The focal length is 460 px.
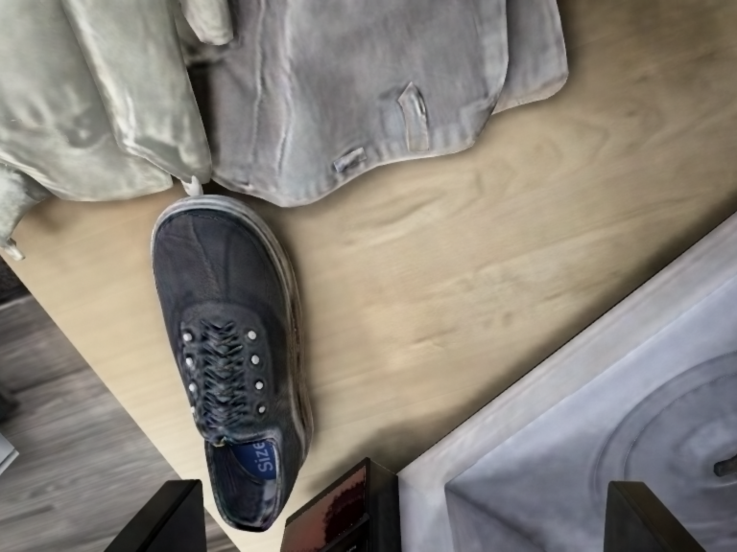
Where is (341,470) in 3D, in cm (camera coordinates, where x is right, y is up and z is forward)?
(-2.3, -16.8, 39.5)

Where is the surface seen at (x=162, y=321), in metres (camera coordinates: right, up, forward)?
(-0.146, -0.033, 0.335)

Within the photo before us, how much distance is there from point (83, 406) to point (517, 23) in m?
1.659

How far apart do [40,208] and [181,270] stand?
113 mm

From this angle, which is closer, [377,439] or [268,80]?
[268,80]

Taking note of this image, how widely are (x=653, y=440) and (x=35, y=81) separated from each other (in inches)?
16.59

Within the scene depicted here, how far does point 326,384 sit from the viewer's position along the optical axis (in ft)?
1.169

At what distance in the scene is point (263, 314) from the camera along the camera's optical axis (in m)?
0.279

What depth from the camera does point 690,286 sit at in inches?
10.16

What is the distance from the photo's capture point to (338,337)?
0.338m

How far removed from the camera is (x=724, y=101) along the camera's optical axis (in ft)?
0.855

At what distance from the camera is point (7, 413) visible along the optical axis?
1487mm

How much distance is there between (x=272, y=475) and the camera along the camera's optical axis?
0.371 metres

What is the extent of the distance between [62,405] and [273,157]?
158.3 centimetres

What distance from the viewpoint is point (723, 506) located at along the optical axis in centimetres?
34.9

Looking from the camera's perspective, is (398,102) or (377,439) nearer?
(398,102)

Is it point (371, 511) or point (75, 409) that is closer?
point (371, 511)
